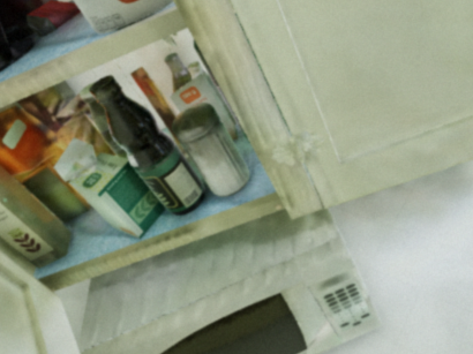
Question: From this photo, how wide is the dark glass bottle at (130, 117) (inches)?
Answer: 2.3

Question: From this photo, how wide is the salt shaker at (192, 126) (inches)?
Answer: 2.6

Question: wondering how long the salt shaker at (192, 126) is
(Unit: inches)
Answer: 5.9

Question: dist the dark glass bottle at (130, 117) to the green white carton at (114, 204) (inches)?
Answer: 5.6

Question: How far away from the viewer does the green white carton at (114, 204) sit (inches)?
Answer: 23.0

